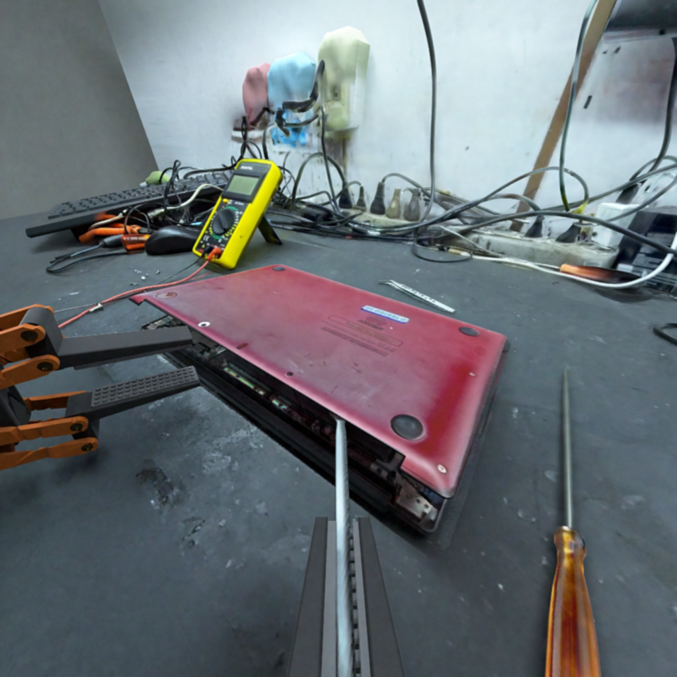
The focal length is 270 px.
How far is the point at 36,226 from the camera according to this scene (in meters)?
0.519

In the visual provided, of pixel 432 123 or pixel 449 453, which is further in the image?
pixel 432 123

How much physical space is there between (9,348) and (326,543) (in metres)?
0.178

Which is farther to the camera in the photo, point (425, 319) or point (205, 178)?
point (205, 178)

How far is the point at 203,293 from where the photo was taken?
303 mm

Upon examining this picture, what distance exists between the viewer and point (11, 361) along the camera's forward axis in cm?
16.0

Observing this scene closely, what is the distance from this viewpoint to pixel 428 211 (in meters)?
0.543

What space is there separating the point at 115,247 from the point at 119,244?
0.039 feet

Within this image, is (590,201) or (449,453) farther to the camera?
(590,201)

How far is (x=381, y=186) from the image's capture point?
576 millimetres

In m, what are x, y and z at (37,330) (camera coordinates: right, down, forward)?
(-0.154, -0.004, 0.139)

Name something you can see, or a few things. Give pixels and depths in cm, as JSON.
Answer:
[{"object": "black keyboard", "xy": [119, 203], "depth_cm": 57.6}, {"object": "red laptop bottom cover", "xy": [377, 347], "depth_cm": 23.7}, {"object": "black cable", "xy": [592, 199], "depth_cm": 41.6}, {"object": "yellow multimeter", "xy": [256, 182], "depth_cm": 44.9}, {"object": "steel tweezers", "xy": [428, 300], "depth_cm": 36.6}, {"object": "orange handled screwdriver", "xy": [574, 647], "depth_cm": 11.5}]

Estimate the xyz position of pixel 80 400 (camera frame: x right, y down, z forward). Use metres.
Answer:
(-0.171, 0.041, 0.180)

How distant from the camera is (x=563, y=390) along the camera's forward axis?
0.792ft

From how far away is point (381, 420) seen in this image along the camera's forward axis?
0.164 meters

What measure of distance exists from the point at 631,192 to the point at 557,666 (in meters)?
0.543

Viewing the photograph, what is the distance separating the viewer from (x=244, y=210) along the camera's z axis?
44.7 cm

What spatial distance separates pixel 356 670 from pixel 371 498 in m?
0.107
